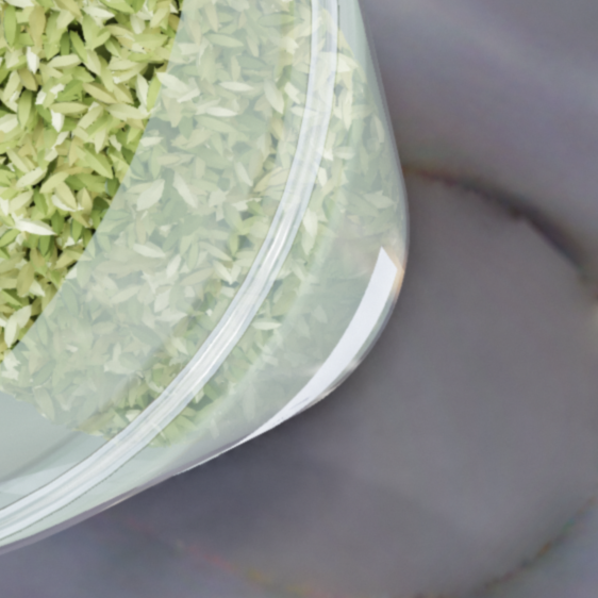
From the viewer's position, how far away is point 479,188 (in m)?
0.142

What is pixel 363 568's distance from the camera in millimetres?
142

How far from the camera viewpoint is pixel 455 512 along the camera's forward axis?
5.48 inches

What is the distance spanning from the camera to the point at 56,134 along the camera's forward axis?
11.3 centimetres

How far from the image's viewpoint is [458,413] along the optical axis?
140 millimetres

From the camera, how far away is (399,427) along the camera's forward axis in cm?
14.2

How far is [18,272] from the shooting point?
0.121 m

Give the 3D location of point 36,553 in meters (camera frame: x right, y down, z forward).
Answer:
(-0.050, 0.050, 0.155)

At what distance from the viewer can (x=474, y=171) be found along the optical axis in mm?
143

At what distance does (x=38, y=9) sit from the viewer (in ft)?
0.354
